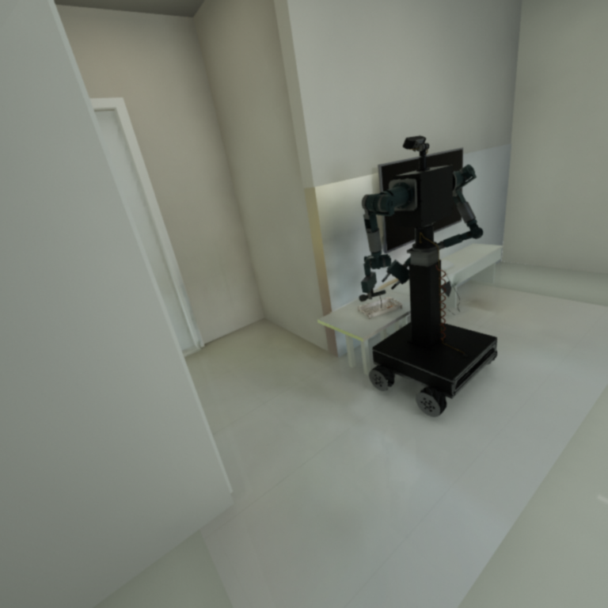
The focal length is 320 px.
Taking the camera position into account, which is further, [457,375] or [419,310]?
[419,310]

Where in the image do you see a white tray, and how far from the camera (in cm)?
[396,306], 226.9 cm

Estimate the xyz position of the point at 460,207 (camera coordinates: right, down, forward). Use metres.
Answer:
(0.961, -0.596, 1.969)

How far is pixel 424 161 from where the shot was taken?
1677 mm

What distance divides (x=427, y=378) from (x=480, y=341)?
0.461m

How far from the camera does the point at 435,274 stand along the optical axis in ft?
6.177

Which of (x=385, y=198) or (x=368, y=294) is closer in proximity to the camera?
(x=385, y=198)

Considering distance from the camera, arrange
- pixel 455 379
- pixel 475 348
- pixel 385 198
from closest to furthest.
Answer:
pixel 385 198, pixel 455 379, pixel 475 348

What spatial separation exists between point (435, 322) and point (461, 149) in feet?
5.851

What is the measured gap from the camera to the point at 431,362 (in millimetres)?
1899

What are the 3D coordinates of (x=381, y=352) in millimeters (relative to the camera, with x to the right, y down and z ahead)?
(509, 318, 2091)

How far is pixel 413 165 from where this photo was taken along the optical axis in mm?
2478

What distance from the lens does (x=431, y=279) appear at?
1.863 metres

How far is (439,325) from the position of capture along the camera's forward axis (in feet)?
6.713

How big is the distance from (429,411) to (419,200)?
1167mm

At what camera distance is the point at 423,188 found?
1.610 metres

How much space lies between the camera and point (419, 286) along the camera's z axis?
1.915 m
